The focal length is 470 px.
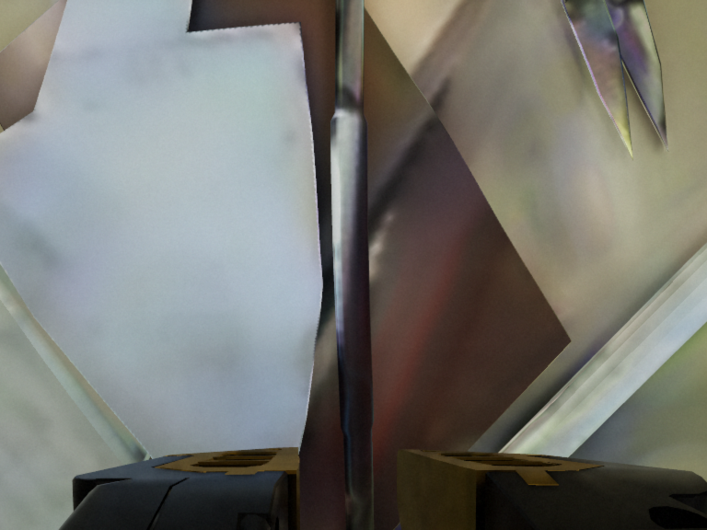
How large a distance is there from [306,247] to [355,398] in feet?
0.157

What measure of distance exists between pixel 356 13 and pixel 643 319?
0.122m

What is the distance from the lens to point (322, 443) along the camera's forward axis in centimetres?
15.1

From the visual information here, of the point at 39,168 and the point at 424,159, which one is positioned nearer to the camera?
the point at 39,168

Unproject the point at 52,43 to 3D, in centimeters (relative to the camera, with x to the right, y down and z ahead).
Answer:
(-8.4, -6.2, 12.6)

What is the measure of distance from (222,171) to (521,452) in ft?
0.407

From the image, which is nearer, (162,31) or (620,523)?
(620,523)

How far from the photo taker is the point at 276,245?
131 millimetres

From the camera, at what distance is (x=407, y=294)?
0.480 feet

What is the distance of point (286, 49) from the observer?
5.00 inches

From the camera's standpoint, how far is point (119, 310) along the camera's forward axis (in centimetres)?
12.2

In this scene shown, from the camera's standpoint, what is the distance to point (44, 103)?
11.7 centimetres

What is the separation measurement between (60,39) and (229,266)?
0.074 metres

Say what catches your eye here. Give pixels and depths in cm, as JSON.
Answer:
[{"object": "metal thread snips", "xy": [617, 40], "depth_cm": 13.8}, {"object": "white tube pen", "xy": [642, 336], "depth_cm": 14.9}, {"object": "white paper", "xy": [152, 154], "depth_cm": 12.2}]

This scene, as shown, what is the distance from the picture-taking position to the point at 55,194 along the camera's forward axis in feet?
0.383

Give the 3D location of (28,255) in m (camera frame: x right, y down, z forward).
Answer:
(-0.084, -0.003, 0.116)

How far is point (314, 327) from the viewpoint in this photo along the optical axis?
0.443 ft
